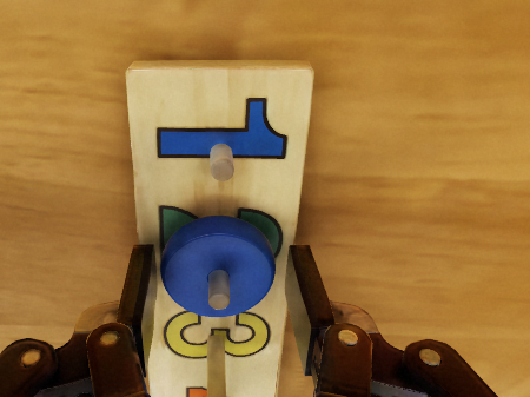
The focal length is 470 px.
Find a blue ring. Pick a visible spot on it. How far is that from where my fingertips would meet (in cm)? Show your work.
Where the fingertips would meet: at (220, 263), depth ≈ 16.8 cm
Blue ring: at (183, 269), depth ≈ 15.4 cm
Ahead = object depth − fingertip depth = 15.4 − 16.8 = -1.4 cm
Right of the fingertips ≈ -1.3 cm
Down from the fingertips ≈ 0.0 cm
Total distance = √(ahead² + right² + down²) = √((-1.4)² + (-1.3)² + 0.0²) = 1.9 cm
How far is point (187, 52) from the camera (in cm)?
14.2
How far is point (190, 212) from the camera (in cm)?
15.6
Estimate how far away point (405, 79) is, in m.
0.147
